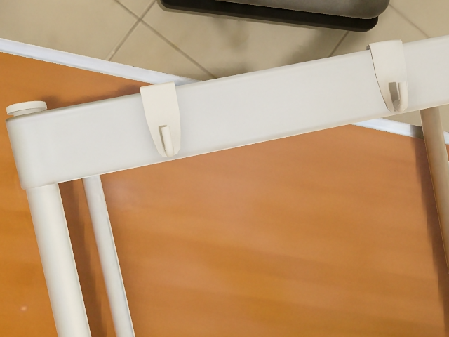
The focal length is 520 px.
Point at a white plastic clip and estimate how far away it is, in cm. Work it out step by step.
Pixel: (388, 56)
Endpoints: (383, 41), (395, 111)
Size in the image = √((395 - 383)² + (111 - 41)²) = 71 px
Physical size ≈ 3.6 cm
Distance from the camera = focal length × physical size / size in the image = 520 × 3.6 / 71 = 26.4 cm
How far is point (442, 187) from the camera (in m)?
0.45
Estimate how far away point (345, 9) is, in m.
1.07
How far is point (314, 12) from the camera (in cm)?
109.4
